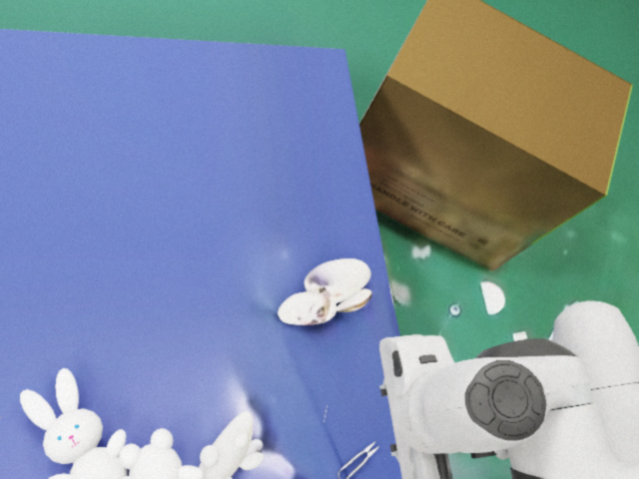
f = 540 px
Measured point to point, the white plush toy at pixel (x=233, y=442) and the white half-disc at pixel (x=495, y=299) are 1.35m apart.
Measured point to point, the surface at (x=554, y=204) and the brown box at pixel (x=438, y=129) are 0.42m apart.
Measured point to point, the surface at (x=554, y=295) and the white plush toys at pixel (x=89, y=460) are 1.76m apart.
Measured point to point, the surface at (x=92, y=221) and the surface at (x=37, y=468) are 0.45m apart.
Measured point to point, the surface at (x=167, y=438) and the surface at (x=423, y=467) are 0.46m apart.
The distance from the camera to the brown box at pixel (x=438, y=129) is 1.59m.
Looking through the camera, the white half-disc at pixel (x=495, y=299) is about 2.00m away.
Comparing how far the surface at (x=92, y=221) and the surface at (x=554, y=204) are from the camera, the nearer is the surface at (x=92, y=221).
